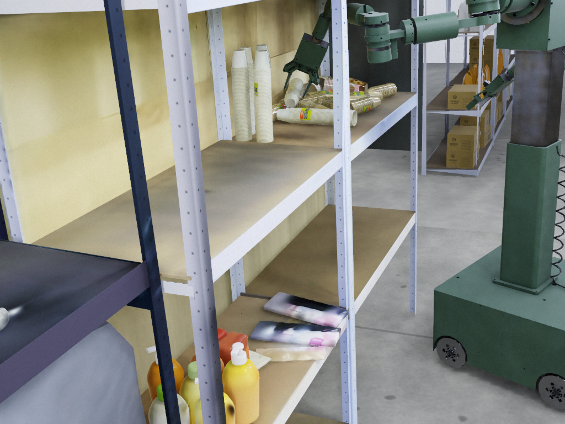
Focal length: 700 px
Out of the spot at pixel (441,275) and the spot at pixel (493,310), which is closer in?

spot at pixel (493,310)

The spot at pixel (554,323) or the spot at pixel (443,366), farther from camera?

spot at pixel (443,366)

What is the distance between the camera and the spot at pixel (379,289), in centimeters? No need to be exact. Leave out the unit.

335

How far off is the spot at pixel (379,289) from the spot at pixel (319,308), in centimeters? No need to be exact. Leave out the unit.

126

